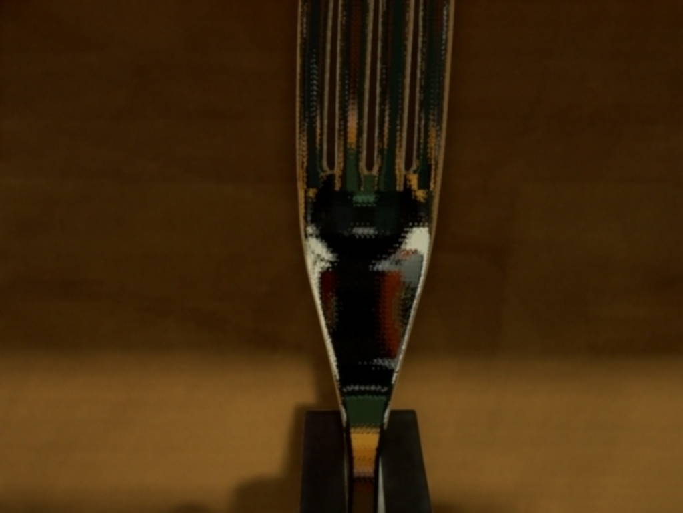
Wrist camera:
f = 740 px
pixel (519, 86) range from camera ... 0.135 m
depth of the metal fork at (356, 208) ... 0.113 m
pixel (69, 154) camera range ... 0.142 m
